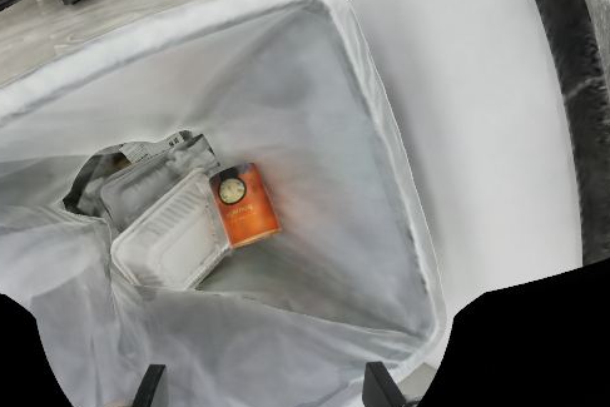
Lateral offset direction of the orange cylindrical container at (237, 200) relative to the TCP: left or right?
left
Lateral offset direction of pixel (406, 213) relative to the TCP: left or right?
right
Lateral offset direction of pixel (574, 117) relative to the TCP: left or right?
right
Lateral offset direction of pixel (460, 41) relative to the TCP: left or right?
right
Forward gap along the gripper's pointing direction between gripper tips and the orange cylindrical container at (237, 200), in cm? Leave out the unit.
38.9
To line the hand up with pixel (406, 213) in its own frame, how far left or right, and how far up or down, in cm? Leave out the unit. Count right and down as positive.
(12.8, -5.0)
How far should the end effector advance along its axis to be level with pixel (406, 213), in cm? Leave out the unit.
15.8
